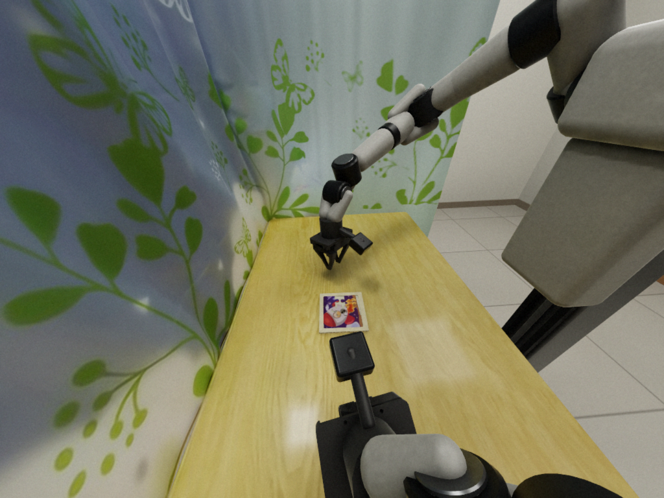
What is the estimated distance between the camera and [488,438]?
0.305 meters

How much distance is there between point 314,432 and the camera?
314 mm

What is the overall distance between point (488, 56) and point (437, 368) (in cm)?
60.7

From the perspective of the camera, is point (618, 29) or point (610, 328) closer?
point (618, 29)

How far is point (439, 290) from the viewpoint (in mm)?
538

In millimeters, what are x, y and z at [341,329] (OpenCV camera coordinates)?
(21, 177, 449)

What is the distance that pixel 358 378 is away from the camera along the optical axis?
0.210m

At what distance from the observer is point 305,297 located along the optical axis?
20.80 inches

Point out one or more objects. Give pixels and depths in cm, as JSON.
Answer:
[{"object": "wooden rocket puzzle board", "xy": [364, 320], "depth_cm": 46.7}]

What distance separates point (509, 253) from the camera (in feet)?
1.598

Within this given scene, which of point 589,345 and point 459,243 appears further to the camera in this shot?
point 459,243

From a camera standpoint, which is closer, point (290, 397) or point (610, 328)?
point (290, 397)

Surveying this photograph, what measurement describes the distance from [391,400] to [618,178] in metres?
0.456

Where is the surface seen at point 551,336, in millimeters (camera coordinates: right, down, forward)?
(566, 227, 526)

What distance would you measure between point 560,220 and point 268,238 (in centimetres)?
76.6

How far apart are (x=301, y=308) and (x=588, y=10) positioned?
0.695 meters

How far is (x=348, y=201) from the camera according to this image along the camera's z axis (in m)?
0.468

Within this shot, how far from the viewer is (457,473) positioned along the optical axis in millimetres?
118
